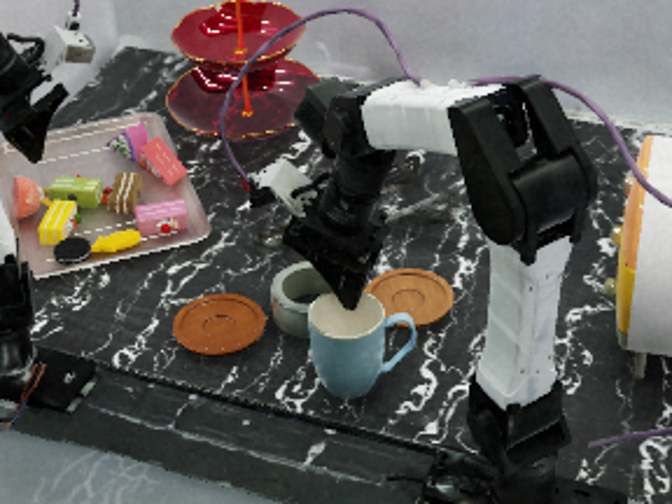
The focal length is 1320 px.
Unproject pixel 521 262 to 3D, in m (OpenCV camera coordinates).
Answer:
(0.158, 0.009, 1.130)

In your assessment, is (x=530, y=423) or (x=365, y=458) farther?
(x=365, y=458)

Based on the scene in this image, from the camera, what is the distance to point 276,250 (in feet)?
5.618

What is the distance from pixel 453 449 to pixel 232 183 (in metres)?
0.604

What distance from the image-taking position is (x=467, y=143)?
110.2 centimetres

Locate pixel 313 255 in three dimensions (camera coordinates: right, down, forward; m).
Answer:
(-0.024, 0.004, 1.422)

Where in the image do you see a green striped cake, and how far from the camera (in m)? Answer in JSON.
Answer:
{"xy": [75, 187], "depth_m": 1.799}

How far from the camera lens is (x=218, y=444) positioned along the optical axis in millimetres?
1447

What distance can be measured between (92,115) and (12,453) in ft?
2.317

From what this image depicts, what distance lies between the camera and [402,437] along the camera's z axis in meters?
1.447

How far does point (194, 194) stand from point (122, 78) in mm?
382

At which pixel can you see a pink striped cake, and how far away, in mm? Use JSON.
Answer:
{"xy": [173, 213], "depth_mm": 1747}

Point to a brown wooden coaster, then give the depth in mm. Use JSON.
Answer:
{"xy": [222, 320], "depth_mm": 1608}

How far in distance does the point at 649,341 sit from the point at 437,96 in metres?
0.419

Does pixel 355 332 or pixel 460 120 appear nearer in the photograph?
pixel 460 120

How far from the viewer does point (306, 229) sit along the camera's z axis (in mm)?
1411

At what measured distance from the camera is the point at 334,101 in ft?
4.297

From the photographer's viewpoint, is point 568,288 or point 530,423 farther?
point 568,288

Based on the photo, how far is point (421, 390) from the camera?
1.503m

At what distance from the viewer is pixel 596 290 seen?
5.357 feet

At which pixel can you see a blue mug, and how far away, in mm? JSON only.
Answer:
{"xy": [337, 358], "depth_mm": 1439}
